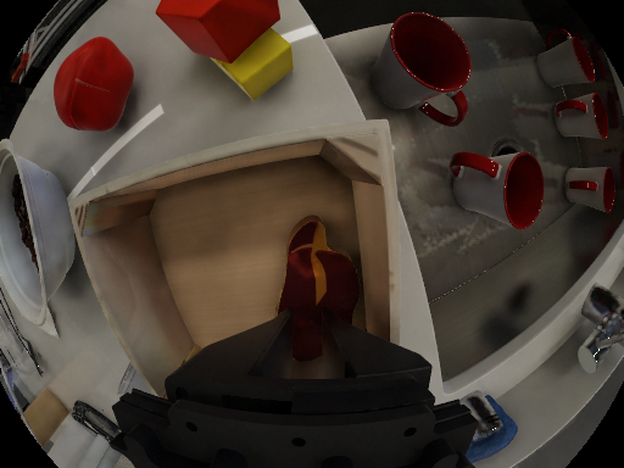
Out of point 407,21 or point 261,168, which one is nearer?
point 261,168

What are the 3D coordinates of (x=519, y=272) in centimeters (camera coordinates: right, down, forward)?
(32.7, 6.0, 27.0)

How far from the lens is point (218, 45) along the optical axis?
6.6cm

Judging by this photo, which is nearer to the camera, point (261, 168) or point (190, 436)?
point (190, 436)

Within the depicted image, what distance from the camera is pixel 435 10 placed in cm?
19.9

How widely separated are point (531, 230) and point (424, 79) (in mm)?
335

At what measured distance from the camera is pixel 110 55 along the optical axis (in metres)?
0.07

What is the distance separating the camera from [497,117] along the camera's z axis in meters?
0.27

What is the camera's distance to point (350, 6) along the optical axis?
0.575ft

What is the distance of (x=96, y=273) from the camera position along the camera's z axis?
0.249ft

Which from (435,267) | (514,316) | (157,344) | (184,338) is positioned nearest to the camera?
(157,344)

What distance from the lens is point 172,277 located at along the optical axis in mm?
135

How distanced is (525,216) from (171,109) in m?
0.37

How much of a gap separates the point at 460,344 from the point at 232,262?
28.0 cm

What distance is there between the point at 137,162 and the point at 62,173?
10.0cm

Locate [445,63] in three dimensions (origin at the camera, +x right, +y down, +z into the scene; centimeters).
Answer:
(14.8, -18.8, 18.6)

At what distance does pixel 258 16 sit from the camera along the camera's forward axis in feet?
0.22
